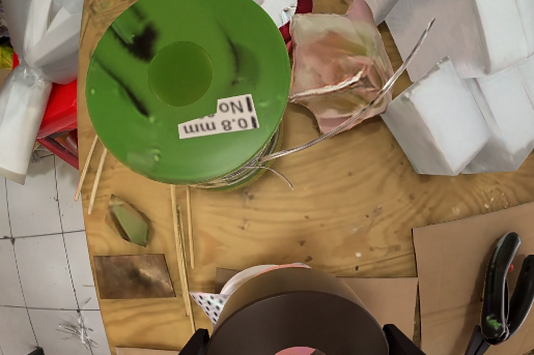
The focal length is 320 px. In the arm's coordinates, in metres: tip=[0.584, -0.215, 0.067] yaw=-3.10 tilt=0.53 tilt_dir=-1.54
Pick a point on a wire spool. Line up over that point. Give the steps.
Wire spool: at (151, 80)
Where the gripper would land: (287, 291)
Error right in the image ~ -0.066 m
Error up in the image ~ 0.104 m
Image right, in the arm's axes = (cos(yaw), sin(yaw)) = (cos(-3.10), sin(-3.10)) = (-0.999, -0.042)
Image up, in the arm's axes = (-sin(yaw), cos(yaw)) = (0.042, -0.999)
Move = error right * image right + error up * image up = -0.066 * (-0.999, -0.042) + 0.104 * (0.042, -0.999) = (0.070, -0.101) m
Goal = tip + move = (0.584, -0.215) + (0.070, -0.101) = (0.654, -0.316) m
Length of the move = sqrt(0.070**2 + (-0.101)**2) = 0.123 m
Lined up before moving (within 0.02 m)? 0.123 >= 0.02, so no
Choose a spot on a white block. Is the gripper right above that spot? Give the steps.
White block: at (421, 128)
Where the gripper would land: (287, 291)
Error right in the image ~ 0.086 m
Error up in the image ~ 0.091 m
Image right, in the arm's axes = (cos(yaw), sin(yaw)) = (cos(-3.10), sin(-3.10)) = (-0.999, -0.042)
Image up, in the arm's axes = (-sin(yaw), cos(yaw)) = (0.042, -0.999)
Move = error right * image right + error up * image up = 0.086 * (-0.999, -0.042) + 0.091 * (0.042, -0.999) = (-0.082, -0.095) m
Goal = tip + move = (0.584, -0.215) + (-0.082, -0.095) = (0.502, -0.310) m
Length of the move = sqrt((-0.082)**2 + (-0.095)**2) = 0.125 m
Lined up (within 0.02 m)? 0.125 >= 0.02, so no
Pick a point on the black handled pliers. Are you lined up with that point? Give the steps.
Black handled pliers: at (498, 315)
Where the gripper would land: (287, 291)
Error right in the image ~ 0.160 m
Error up in the image ~ -0.045 m
Image right, in the arm's axes = (cos(yaw), sin(yaw)) = (cos(-3.10), sin(-3.10)) = (-0.999, -0.042)
Image up, in the arm's axes = (-sin(yaw), cos(yaw)) = (0.042, -0.999)
Move = error right * image right + error up * image up = 0.160 * (-0.999, -0.042) + (-0.045) * (0.042, -0.999) = (-0.162, 0.038) m
Goal = tip + move = (0.584, -0.215) + (-0.162, 0.038) = (0.422, -0.177) m
Length of the move = sqrt((-0.162)**2 + 0.038**2) = 0.166 m
Lined up (within 0.02 m)? 0.166 >= 0.02, so no
